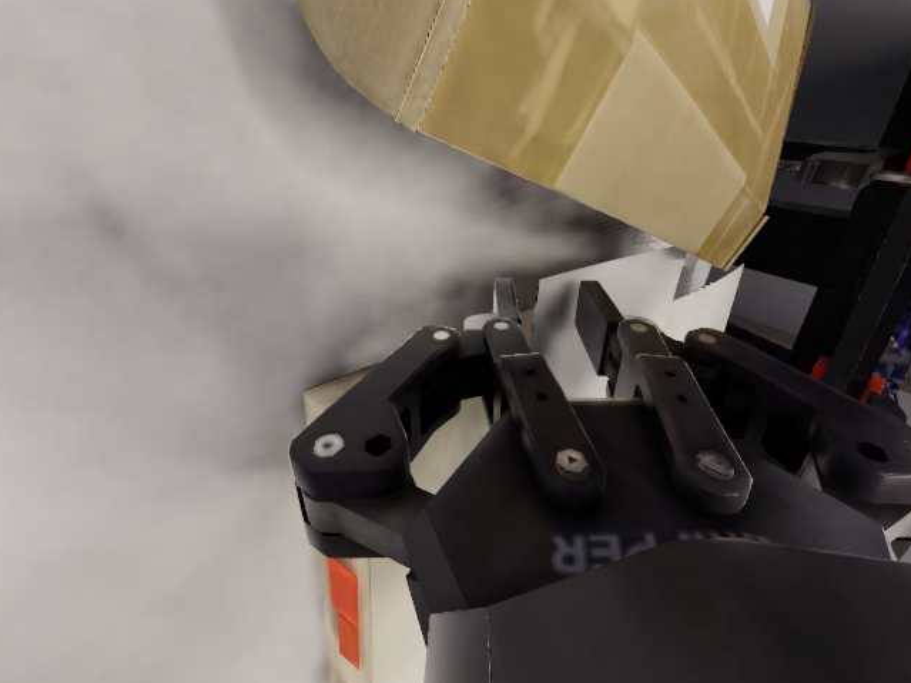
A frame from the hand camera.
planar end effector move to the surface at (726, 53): Right by 6.6 cm / up by 9.1 cm.
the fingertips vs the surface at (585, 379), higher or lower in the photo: Higher.
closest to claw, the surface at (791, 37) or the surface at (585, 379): The surface at (585, 379).
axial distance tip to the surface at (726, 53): 2.4 cm.
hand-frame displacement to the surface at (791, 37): Right by 13.8 cm / up by 10.5 cm / forward by 9.7 cm.
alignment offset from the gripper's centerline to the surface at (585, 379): Right by 3.0 cm / down by 5.7 cm.
